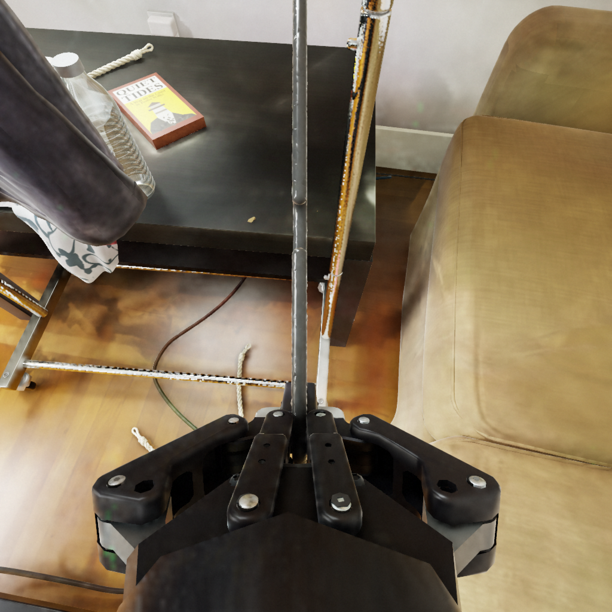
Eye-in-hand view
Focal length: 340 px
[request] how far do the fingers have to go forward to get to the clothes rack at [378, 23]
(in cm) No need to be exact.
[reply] about 10 cm
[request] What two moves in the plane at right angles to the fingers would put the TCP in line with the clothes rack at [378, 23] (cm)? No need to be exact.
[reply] 6 cm right and 25 cm up
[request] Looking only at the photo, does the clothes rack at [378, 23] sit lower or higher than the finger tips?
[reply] higher
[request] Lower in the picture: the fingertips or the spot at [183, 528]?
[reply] the spot at [183, 528]
